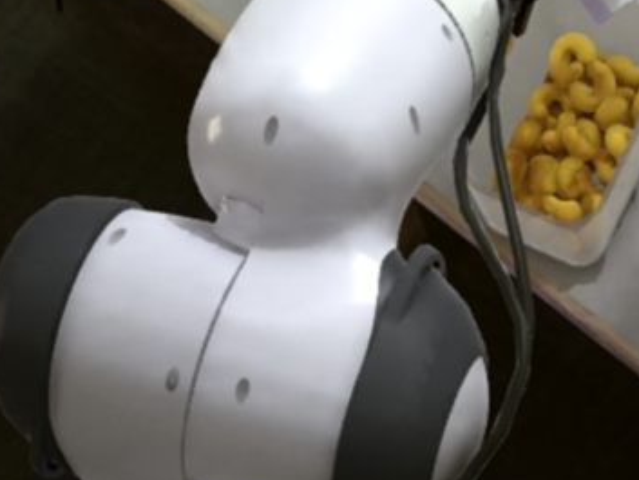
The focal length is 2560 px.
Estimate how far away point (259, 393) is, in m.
1.036
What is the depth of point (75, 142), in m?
2.625
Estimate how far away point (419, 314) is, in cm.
104.9
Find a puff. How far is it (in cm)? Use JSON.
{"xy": [560, 48], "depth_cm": 176.8}
